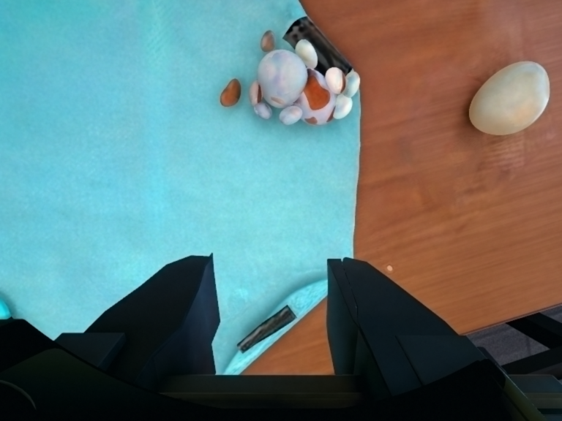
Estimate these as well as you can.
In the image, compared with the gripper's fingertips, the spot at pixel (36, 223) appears higher.
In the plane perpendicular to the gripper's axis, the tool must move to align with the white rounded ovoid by 154 mm to the right and 62 mm up.
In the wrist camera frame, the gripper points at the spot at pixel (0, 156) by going up.
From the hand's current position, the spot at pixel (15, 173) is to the left.
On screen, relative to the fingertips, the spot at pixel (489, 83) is higher.
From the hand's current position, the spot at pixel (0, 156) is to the left.
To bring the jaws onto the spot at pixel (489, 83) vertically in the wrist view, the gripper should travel 73 mm up.
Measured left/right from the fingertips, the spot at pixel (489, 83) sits 147 mm to the right.
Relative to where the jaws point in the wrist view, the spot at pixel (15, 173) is 15 mm up.
